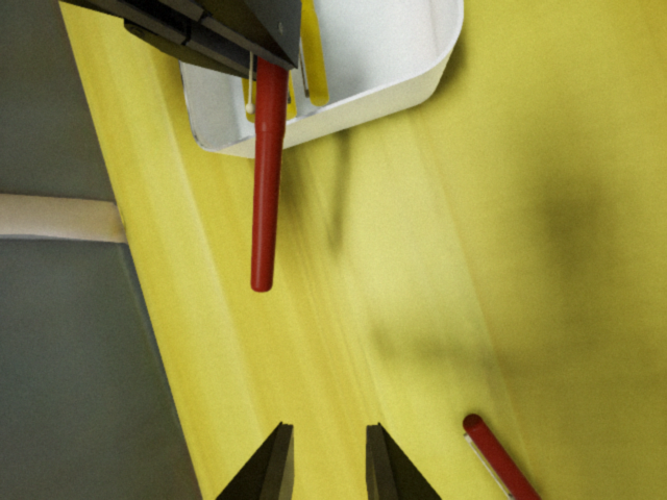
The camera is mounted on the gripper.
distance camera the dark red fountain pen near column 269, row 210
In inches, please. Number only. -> 4.7
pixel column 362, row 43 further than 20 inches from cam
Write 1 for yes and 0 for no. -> 0
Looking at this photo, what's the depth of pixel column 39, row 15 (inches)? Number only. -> 11.8
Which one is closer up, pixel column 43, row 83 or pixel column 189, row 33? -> pixel column 189, row 33
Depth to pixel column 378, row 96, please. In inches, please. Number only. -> 5.3
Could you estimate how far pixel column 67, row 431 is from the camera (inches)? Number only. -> 9.2
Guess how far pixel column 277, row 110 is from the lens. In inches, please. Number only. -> 4.4
